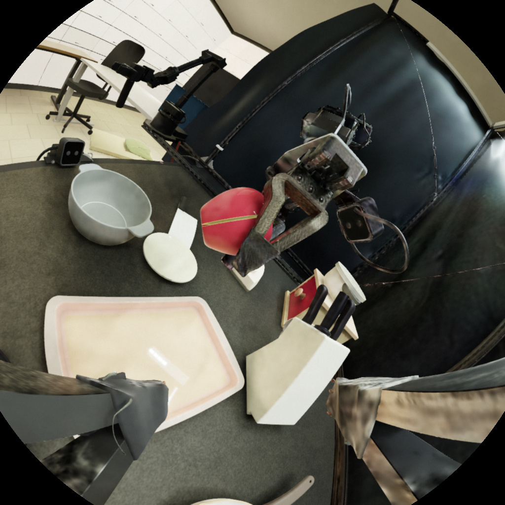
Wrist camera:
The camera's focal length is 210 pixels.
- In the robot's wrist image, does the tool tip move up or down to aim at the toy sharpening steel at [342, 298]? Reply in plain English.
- Camera frame says up.
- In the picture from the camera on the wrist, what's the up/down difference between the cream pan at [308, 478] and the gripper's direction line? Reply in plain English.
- 226 millimeters down in the wrist view.
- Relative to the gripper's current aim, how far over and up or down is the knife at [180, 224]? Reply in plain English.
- Translate 143 millimeters to the left and 147 millimeters up.
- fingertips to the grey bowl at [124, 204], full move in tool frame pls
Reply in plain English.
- 207 millimeters to the left, 153 millimeters up and 208 millimeters forward from the fingertips.
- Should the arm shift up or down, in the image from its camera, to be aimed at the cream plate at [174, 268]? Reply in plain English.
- Direction: up.
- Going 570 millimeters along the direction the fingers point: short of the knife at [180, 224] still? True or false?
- false
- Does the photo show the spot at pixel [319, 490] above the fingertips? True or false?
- False.
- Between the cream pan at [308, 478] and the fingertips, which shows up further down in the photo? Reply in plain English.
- The cream pan at [308, 478] is further down in the photo.
